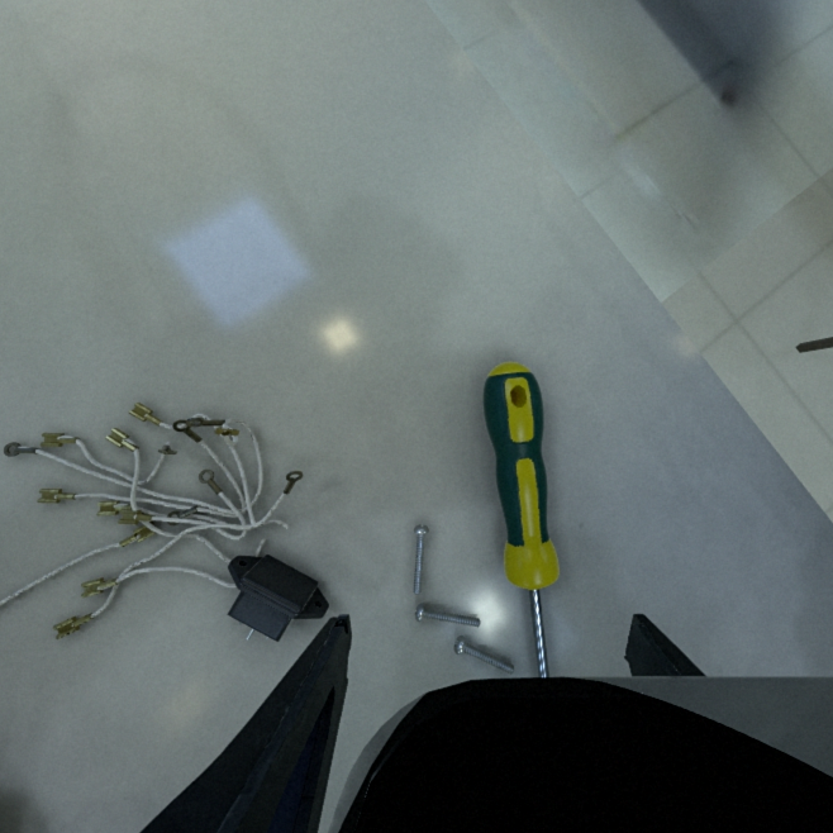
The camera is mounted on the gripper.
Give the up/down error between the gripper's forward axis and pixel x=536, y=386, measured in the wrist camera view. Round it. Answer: up: 4 centimeters
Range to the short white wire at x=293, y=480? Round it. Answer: 15 centimeters
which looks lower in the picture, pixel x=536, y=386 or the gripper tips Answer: the gripper tips
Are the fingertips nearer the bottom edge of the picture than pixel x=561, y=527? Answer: yes
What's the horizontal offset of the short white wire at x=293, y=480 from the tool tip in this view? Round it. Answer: left: 8 centimeters
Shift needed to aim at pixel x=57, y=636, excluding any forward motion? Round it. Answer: left: 19 centimeters / down: 6 centimeters
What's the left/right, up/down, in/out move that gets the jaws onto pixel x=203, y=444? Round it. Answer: left: 14 centimeters / up: 1 centimeter / forward: 8 centimeters
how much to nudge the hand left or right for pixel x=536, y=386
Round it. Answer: right: 3 centimeters
